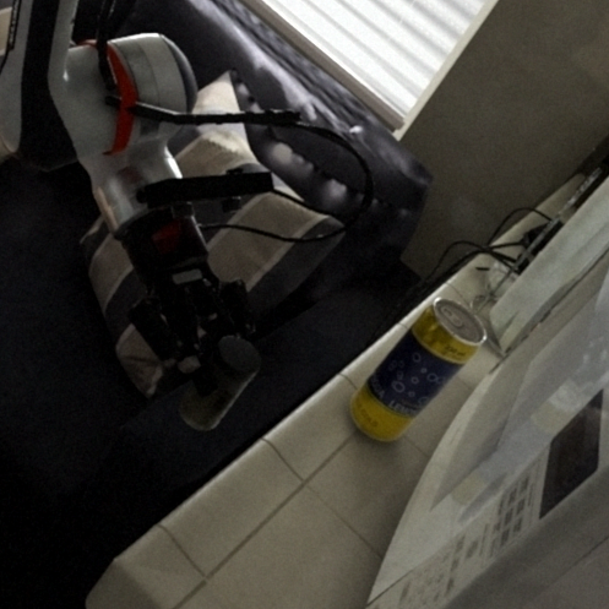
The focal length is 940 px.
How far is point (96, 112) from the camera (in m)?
0.80
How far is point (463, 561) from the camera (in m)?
0.58
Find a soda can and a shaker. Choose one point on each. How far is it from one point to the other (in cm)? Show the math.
Soda can: at (403, 379), depth ~ 85.2 cm
Shaker: at (213, 412), depth ~ 88.3 cm
Offset across the image ~ 17.7 cm
Depth offset = 88.3 - 85.2 = 3.1 cm
Total distance = sqrt(offset across the image**2 + depth offset**2) = sqrt(17.7**2 + 3.1**2) = 18.0 cm
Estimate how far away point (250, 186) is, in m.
0.88
